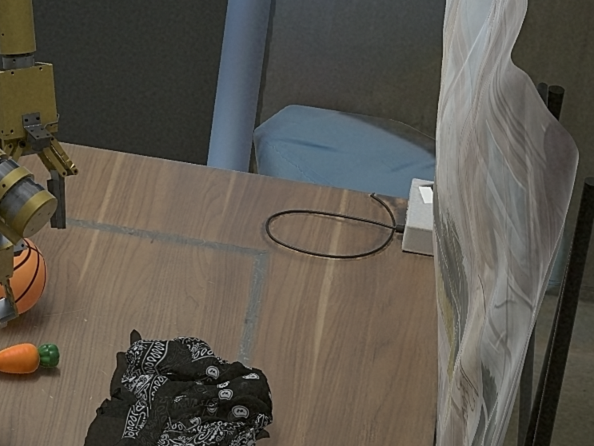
### Which of these is closer to the viewer: the orange carrot seen at (6, 360) or pixel (560, 165)?
pixel (560, 165)

### quick check: pixel (77, 39) or pixel (66, 242) closer to cam?
pixel (66, 242)

### Tell me the distance between the black bandana seen at (173, 381) and the orange carrot seen at (6, 360).
approx. 0.8 feet

### Estimate the true distance between pixel (396, 308) and pixel (66, 242).
approx. 1.6 feet

### Say how much deeper pixel (428, 411) sits than pixel (473, 149).
approx. 2.1 feet

